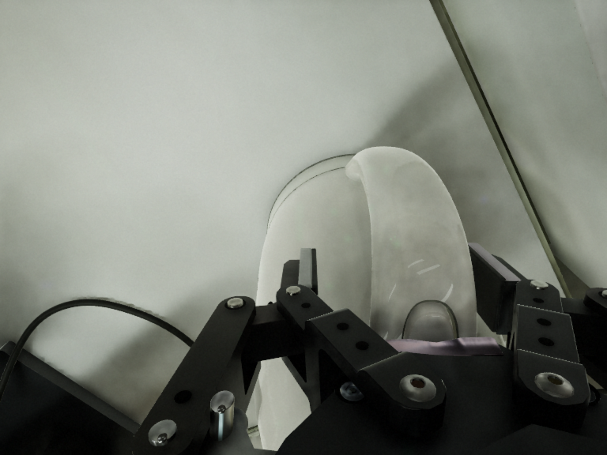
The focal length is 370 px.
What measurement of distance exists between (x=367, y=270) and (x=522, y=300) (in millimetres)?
77

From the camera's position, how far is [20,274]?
15.25 inches

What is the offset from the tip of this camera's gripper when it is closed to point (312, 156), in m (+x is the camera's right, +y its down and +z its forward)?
(-0.030, -0.077, 0.146)

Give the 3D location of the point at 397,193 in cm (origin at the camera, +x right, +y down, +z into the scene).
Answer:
(3.3, -1.2, 13.2)

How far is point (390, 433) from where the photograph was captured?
0.235ft

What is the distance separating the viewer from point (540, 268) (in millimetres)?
365

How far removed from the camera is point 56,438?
19.43 inches

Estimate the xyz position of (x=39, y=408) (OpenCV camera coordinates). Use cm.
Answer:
(-32.8, 22.5, 46.5)

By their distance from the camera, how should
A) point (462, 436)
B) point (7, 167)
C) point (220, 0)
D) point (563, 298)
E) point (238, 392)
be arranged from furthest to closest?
1. point (7, 167)
2. point (220, 0)
3. point (563, 298)
4. point (238, 392)
5. point (462, 436)

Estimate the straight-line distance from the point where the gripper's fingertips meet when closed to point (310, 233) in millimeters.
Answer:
64

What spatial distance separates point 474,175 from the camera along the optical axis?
32.3 centimetres

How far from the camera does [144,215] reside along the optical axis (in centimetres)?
35.1

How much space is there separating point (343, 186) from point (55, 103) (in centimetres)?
24.5

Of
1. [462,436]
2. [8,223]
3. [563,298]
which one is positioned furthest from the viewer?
[8,223]

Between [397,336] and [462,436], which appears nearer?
[462,436]

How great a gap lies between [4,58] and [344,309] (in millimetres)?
343

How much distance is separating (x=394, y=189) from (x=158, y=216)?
0.903 feet

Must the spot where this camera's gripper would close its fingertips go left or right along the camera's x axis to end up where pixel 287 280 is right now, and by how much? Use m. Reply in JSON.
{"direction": "left", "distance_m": 0.044}

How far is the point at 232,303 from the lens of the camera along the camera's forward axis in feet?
0.385

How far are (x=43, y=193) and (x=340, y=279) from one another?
308mm

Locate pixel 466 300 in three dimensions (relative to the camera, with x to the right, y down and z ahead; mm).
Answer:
(50, 22, 115)

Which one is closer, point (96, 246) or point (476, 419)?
point (476, 419)

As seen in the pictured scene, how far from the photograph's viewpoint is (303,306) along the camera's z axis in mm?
114

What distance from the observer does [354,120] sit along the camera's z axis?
0.999 feet

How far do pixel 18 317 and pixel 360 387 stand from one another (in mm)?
474

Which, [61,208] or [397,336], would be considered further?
[61,208]

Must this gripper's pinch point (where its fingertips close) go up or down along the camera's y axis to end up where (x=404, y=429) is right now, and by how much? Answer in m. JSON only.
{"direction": "down", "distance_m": 0.022}
